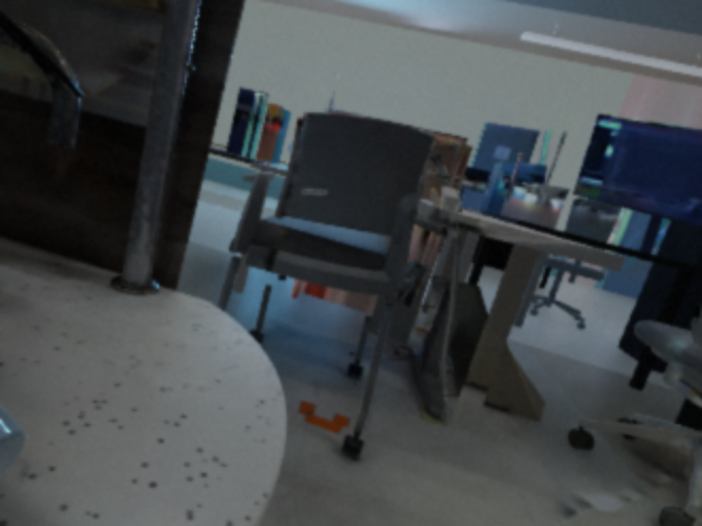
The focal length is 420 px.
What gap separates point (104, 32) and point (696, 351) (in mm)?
1676

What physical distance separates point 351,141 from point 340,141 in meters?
0.024

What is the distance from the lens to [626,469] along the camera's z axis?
1.612m

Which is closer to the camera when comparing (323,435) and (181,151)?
(181,151)

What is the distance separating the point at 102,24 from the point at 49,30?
51mm

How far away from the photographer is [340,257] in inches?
42.47

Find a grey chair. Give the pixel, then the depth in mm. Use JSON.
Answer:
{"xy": [321, 238], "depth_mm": 1094}

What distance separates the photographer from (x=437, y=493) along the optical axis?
1150 mm

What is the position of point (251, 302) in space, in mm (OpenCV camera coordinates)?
(-530, 188, 2053)

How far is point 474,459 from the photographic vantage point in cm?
135.9

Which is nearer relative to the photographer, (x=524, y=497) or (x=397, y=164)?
(x=397, y=164)

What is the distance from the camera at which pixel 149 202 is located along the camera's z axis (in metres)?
0.345

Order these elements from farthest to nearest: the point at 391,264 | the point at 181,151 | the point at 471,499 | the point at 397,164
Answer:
1. the point at 471,499
2. the point at 391,264
3. the point at 397,164
4. the point at 181,151

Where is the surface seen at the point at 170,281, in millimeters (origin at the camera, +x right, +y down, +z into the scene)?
(-183, 17, 395)

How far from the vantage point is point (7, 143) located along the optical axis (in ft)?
1.221

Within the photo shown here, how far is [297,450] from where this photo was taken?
3.666 ft

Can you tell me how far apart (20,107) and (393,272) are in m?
0.822

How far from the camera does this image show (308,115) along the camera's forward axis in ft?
2.990
